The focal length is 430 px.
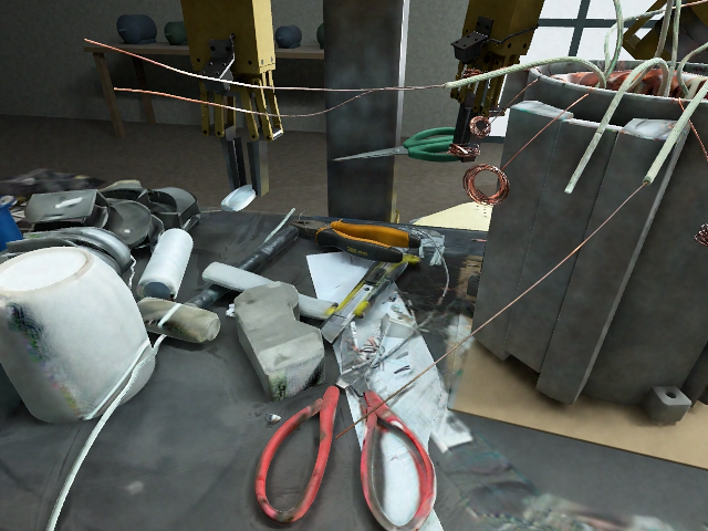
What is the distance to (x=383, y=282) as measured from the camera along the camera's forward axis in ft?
1.537

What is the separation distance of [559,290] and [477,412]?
11.4 cm

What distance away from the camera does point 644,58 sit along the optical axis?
47.3 cm

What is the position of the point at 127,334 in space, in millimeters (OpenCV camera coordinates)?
(-178, 54, 336)

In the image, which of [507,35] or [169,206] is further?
[169,206]

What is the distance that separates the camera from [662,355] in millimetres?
312

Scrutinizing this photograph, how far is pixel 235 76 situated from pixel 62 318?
0.310m

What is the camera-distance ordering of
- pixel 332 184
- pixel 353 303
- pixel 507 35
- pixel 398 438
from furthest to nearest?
1. pixel 332 184
2. pixel 507 35
3. pixel 353 303
4. pixel 398 438

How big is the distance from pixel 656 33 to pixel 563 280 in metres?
0.356

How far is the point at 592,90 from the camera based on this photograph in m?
0.264

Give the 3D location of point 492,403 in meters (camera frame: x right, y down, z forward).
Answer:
(0.112, 0.111, 0.343)

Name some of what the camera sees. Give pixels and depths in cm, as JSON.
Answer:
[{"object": "red handled scissors", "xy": [332, 393], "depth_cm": 34.0}, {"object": "grey block", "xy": [262, 330], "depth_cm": 37.0}]

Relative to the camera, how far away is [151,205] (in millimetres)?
625

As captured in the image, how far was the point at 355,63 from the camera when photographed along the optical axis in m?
0.775

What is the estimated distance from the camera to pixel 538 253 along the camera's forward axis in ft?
1.003

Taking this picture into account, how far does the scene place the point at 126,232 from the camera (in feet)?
1.740

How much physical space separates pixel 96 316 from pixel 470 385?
29.6cm

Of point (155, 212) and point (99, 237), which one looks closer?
point (99, 237)
